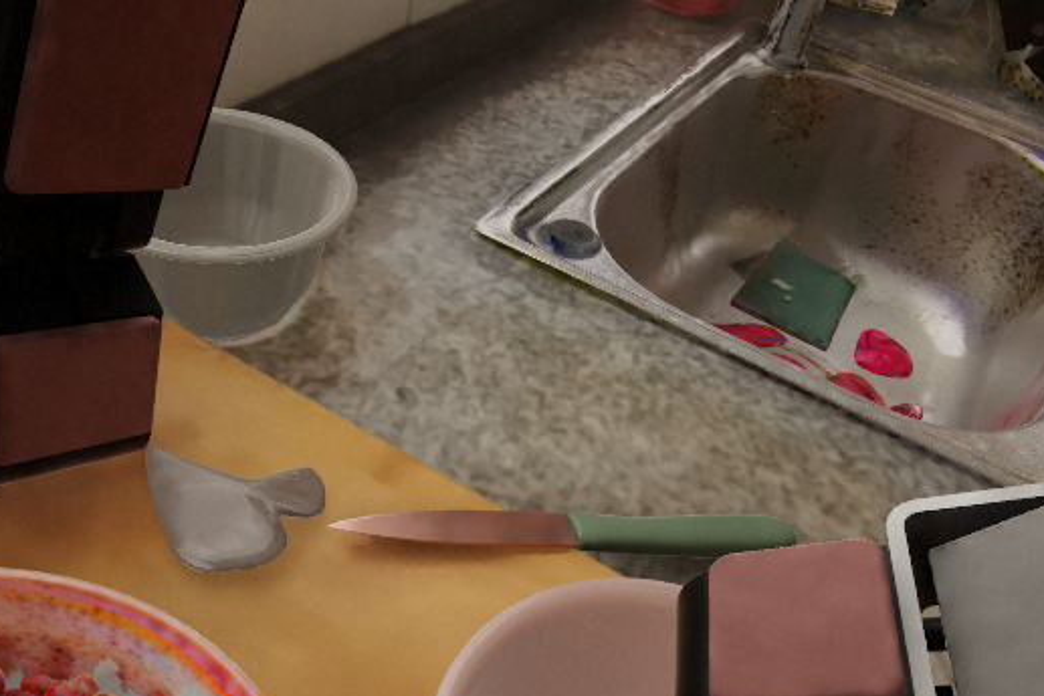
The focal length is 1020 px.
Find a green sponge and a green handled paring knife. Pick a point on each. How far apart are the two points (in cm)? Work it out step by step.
Green sponge: at (802, 301), depth ≈ 86.8 cm
Green handled paring knife: at (665, 531), depth ≈ 40.1 cm
Gap across the image ≈ 23.5 cm
Depth gap = 86.8 − 40.1 = 46.7 cm
Straight-line distance = √(gap across the image² + depth gap²) = √(23.5² + 46.7²) = 52.3 cm
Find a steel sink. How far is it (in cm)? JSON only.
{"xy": [933, 212], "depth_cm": 87.2}
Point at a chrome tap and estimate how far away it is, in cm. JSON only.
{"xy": [796, 37], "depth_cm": 83.0}
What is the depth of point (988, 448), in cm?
51.5
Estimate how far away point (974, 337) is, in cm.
86.3
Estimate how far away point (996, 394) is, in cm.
71.7
